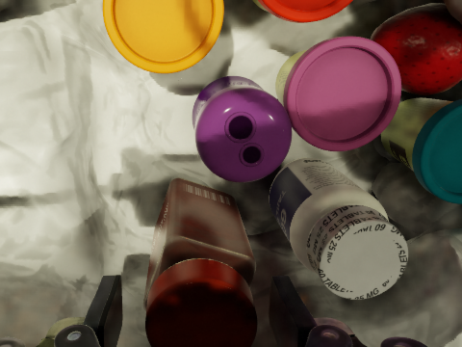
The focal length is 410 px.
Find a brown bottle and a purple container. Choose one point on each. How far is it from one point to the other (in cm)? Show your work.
Brown bottle: pixel (185, 229), depth ≈ 18.2 cm
Purple container: pixel (235, 134), depth ≈ 17.9 cm
Difference in the image plane ≈ 4.8 cm
Depth difference = 18.2 − 17.9 = 0.3 cm
Straight-line distance = √(difference in the image plane² + depth difference²) = √(4.8² + 0.3²) = 4.8 cm
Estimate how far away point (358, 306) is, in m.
0.191
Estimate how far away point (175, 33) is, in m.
0.175
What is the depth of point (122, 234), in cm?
25.7
